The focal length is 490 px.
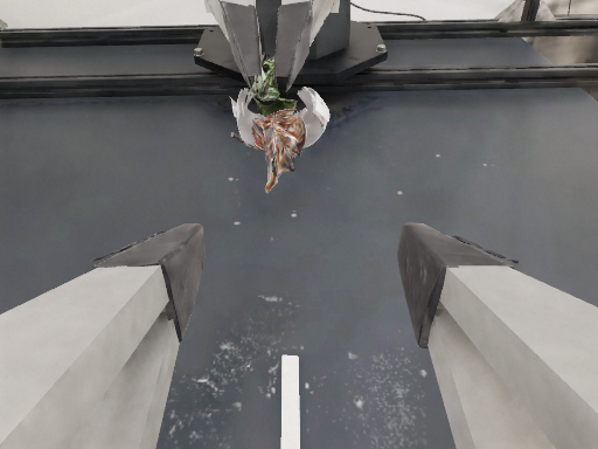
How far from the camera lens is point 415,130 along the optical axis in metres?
0.46

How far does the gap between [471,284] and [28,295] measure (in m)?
0.29

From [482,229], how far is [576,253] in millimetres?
60

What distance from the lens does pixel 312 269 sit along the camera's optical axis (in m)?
0.32

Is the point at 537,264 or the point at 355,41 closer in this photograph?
the point at 537,264

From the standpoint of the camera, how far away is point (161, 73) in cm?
53.1

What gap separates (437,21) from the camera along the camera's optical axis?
66.9 cm

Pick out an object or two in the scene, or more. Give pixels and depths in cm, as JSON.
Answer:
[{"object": "candy", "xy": [278, 129], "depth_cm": 15.4}]

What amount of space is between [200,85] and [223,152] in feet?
0.45

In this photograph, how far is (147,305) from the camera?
0.08m

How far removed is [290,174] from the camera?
405 mm

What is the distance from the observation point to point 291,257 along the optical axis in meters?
0.33

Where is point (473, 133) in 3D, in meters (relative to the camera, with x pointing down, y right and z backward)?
(-0.084, 0.163, -0.457)

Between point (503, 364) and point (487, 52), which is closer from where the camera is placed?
point (503, 364)

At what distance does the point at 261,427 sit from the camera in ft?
0.76

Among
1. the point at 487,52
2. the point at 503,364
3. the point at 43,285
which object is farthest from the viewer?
the point at 487,52

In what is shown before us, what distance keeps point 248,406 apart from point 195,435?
0.091 ft

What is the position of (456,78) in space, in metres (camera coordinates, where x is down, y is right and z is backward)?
(-0.158, 0.171, -0.534)
